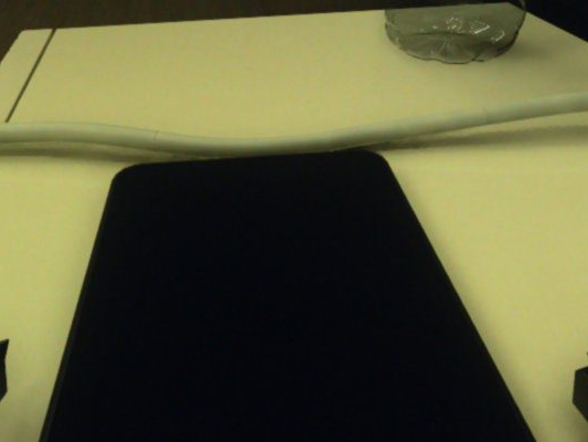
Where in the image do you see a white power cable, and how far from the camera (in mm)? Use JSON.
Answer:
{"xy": [551, 104], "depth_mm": 186}

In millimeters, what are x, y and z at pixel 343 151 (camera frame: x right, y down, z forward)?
(16, -23, 172)

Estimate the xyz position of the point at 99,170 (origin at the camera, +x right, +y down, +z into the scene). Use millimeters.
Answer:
(-66, -17, 178)

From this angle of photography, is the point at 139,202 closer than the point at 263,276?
No

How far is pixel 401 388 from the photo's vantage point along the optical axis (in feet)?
0.33

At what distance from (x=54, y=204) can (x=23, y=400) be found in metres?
0.07

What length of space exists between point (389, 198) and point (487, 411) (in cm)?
6.9

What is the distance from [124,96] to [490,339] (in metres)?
0.18

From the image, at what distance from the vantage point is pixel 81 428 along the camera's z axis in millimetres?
93

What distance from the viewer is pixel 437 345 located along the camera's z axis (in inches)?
4.23

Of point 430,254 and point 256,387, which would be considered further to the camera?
point 430,254

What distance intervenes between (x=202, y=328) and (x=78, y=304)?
1.16 inches

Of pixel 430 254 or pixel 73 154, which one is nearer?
pixel 430 254

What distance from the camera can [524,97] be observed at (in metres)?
0.23

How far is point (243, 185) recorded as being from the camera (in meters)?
0.16

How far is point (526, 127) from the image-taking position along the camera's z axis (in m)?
0.20

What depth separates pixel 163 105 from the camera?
22.0 centimetres

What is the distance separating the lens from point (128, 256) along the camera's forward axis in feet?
0.43
